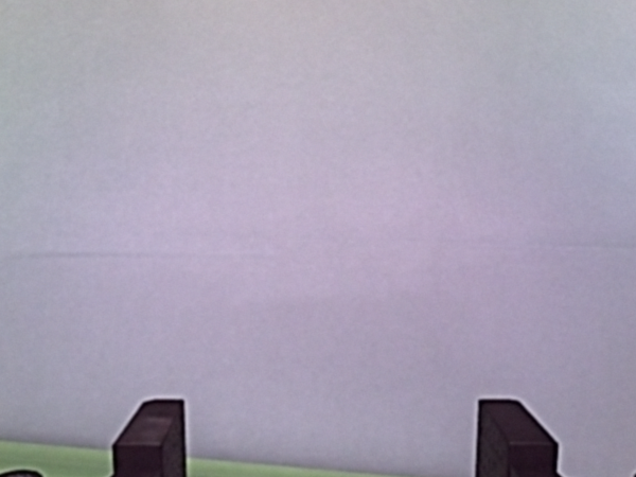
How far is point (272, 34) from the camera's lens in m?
0.260

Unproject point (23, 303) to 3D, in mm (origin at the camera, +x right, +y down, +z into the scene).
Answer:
(-90, 20, 188)

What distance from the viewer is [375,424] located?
184 millimetres

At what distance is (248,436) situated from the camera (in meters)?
0.177

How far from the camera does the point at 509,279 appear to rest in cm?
21.5

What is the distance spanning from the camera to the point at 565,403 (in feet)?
0.641

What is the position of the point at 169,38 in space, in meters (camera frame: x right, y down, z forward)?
(-0.060, -0.081, 0.251)

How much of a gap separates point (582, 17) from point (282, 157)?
16.7 cm

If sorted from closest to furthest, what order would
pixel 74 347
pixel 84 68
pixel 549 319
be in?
1. pixel 74 347
2. pixel 549 319
3. pixel 84 68

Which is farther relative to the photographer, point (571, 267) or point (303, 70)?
point (303, 70)

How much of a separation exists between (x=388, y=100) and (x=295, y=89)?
1.48 inches

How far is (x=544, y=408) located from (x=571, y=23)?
0.608 ft

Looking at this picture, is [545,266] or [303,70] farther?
[303,70]

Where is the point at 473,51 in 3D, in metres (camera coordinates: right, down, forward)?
(0.067, -0.081, 0.271)

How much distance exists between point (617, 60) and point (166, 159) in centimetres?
20.3

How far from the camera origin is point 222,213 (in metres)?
0.213

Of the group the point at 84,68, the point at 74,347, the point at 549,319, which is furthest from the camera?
the point at 84,68

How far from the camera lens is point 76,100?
0.229 meters

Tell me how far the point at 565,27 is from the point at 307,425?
219mm

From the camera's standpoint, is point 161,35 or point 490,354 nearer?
point 490,354

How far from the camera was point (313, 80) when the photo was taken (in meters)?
0.250

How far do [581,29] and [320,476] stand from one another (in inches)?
9.19

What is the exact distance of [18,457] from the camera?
6.26 inches
